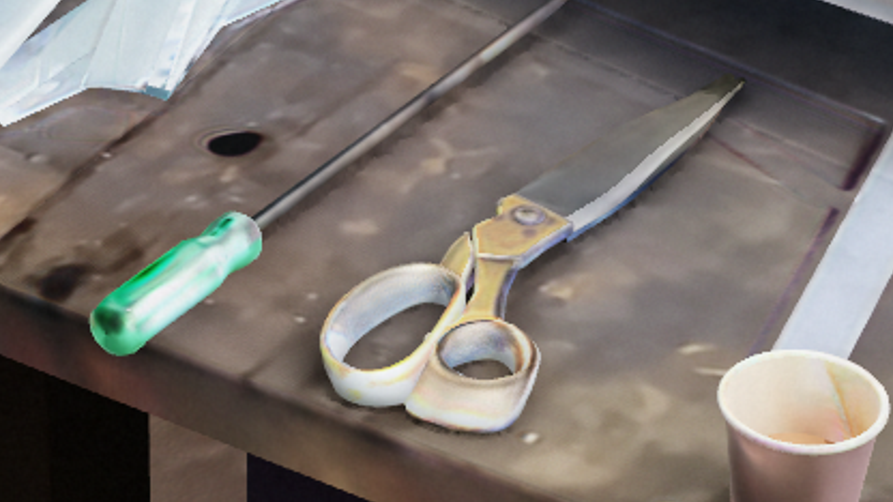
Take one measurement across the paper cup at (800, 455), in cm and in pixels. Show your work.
Actual size ≈ 4.2 cm
Opposite edges: (728, 455), (870, 455)
Size in pixels = 870 − 728 = 142 px
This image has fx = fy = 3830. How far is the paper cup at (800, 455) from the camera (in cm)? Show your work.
Distance = focal length × actual size / size in pixels = 3830 × 4.2 / 142 = 113.3 cm
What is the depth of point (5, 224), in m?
1.284
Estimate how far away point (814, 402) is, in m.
1.155
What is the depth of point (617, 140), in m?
1.324
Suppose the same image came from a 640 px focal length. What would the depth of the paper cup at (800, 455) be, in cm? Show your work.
Distance = focal length × actual size / size in pixels = 640 × 4.2 / 142 = 18.9 cm
